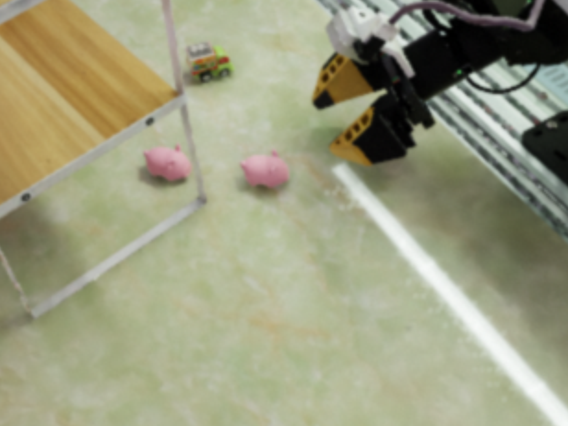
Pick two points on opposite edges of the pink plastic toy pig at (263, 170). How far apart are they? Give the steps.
Real size ≈ 4.4 cm
Endpoints: (245, 178), (285, 162)
Size in pixels = √((285 − 245)² + (178 − 162)²) = 43 px
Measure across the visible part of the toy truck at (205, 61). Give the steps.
Real size ≈ 4.5 cm
Endpoints: (190, 66), (227, 55)
Size in pixels = √((227 − 190)² + (66 − 55)²) = 39 px
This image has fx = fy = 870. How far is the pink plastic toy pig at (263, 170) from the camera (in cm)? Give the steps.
Depth = focal length × real size ÷ size in pixels = 870 × 4.4 ÷ 43 = 89.0 cm
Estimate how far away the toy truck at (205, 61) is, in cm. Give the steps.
Depth = focal length × real size ÷ size in pixels = 870 × 4.5 ÷ 39 = 100.4 cm
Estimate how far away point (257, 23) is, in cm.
106.4
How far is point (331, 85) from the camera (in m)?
0.882
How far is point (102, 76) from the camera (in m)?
0.786
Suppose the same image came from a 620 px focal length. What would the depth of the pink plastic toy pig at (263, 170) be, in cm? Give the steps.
Depth = focal length × real size ÷ size in pixels = 620 × 4.4 ÷ 43 = 63.4 cm
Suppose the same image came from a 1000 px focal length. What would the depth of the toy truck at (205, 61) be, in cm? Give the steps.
Depth = focal length × real size ÷ size in pixels = 1000 × 4.5 ÷ 39 = 115.4 cm
